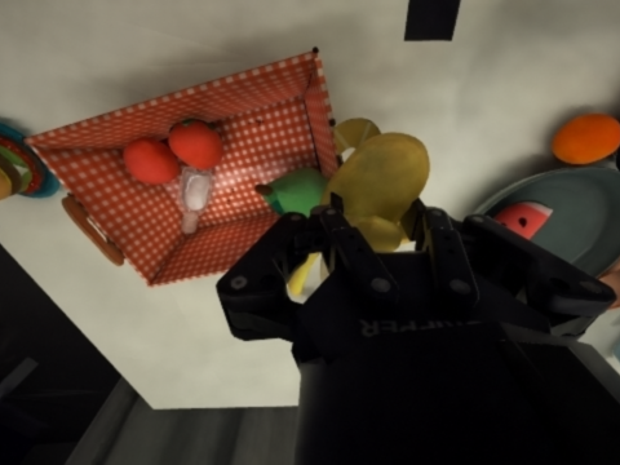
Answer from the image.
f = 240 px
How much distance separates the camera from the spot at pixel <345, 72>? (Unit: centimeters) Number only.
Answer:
26.3
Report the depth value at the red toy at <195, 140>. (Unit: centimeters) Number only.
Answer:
24.7
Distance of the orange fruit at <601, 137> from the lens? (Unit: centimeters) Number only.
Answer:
23.9
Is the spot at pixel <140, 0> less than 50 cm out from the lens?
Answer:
Yes
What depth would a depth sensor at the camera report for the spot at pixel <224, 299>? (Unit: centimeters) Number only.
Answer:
8.3
